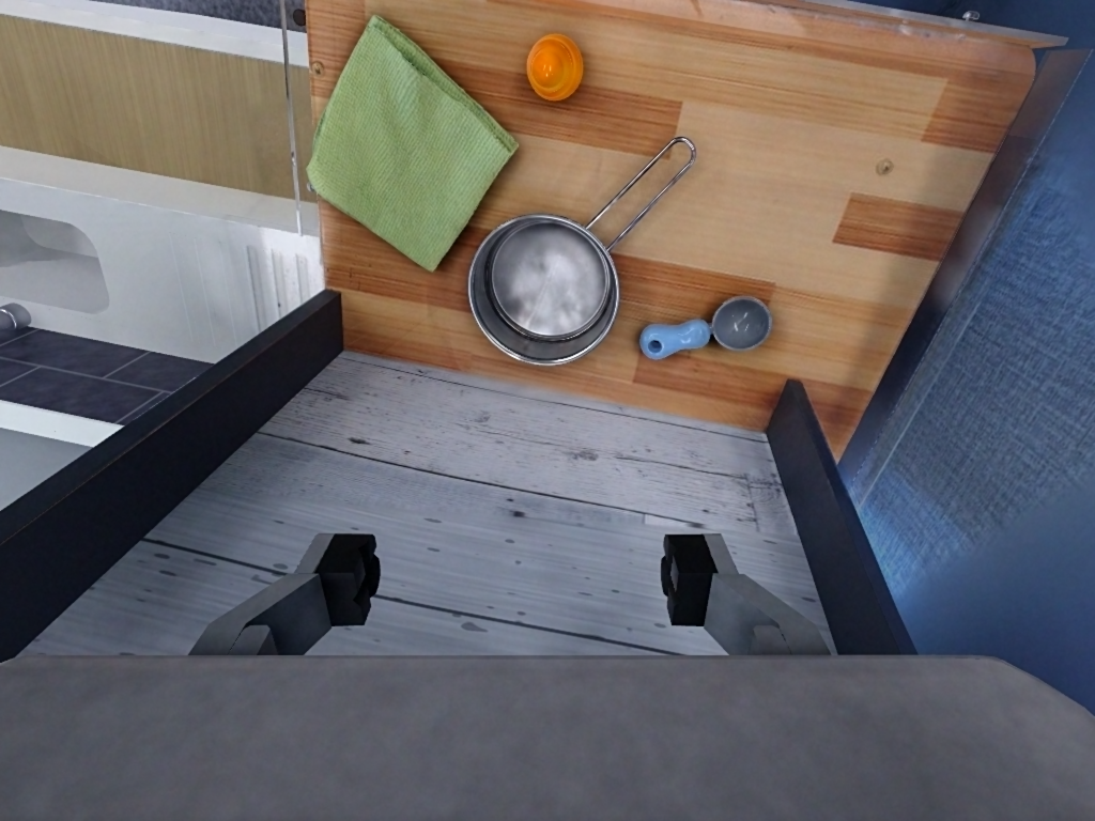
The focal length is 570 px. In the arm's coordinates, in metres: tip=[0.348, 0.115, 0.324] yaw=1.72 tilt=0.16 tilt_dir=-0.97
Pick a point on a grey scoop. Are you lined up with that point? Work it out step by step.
Grey scoop: at (740, 321)
Spot straight below the gripper: (591, 272)
Gap right in the picture ≈ 0.100 m
Gap up in the picture ≈ -0.029 m
Picture right, in the arm's axes = (cos(yaw), sin(yaw)) = (cos(1.72), sin(1.72)) = (-0.149, 0.989)
Picture up, in the arm's axes = (-sin(yaw), cos(yaw)) = (-0.989, -0.149)
Move = gap right × picture right + gap up × picture up = 0.100 × (-0.149, 0.989) + (-0.029) × (-0.989, -0.149) = (0.014, 0.103) m
Goal = tip + move = (0.348, 0.115) + (0.014, 0.103) = (0.362, 0.218) m
Distance to move = √(0.014² + 0.103²) = 0.104 m
Lined up (within 0.02 m)? 0.104 ≥ 0.02, so no
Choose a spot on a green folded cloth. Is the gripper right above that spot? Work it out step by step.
Green folded cloth: at (410, 175)
Spot straight below the gripper: (591, 272)
Gap right in the picture ≈ -0.115 m
Gap up in the picture ≈ 0.059 m
Picture right, in the arm's axes = (cos(yaw), sin(yaw)) = (cos(1.72), sin(1.72)) = (-0.149, 0.989)
Picture up, in the arm's axes = (-sin(yaw), cos(yaw)) = (-0.989, -0.149)
Move = gap right × picture right + gap up × picture up = -0.115 × (-0.149, 0.989) + 0.059 × (-0.989, -0.149) = (-0.041, -0.123) m
Goal = tip + move = (0.348, 0.115) + (-0.041, -0.123) = (0.307, -0.008) m
Distance to move = √((-0.041)² + (-0.123)²) = 0.130 m
Lined up (within 0.02 m)? 0.130 ≥ 0.02, so no
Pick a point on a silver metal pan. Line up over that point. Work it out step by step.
Silver metal pan: at (529, 292)
Spot straight below the gripper: (591, 272)
Gap right in the picture ≈ -0.042 m
Gap up in the picture ≈ -0.015 m
Picture right, in the arm's axes = (cos(yaw), sin(yaw)) = (cos(1.72), sin(1.72)) = (-0.149, 0.989)
Picture up, in the arm's axes = (-sin(yaw), cos(yaw)) = (-0.989, -0.149)
Move = gap right × picture right + gap up × picture up = -0.042 × (-0.149, 0.989) + (-0.015) × (-0.989, -0.149) = (0.021, -0.039) m
Goal = tip + move = (0.348, 0.115) + (0.021, -0.039) = (0.369, 0.076) m
Distance to move = √(0.021² + (-0.039)²) = 0.044 m
Lined up to begin with (within 0.02 m)? 0.044 ≥ 0.02, so no
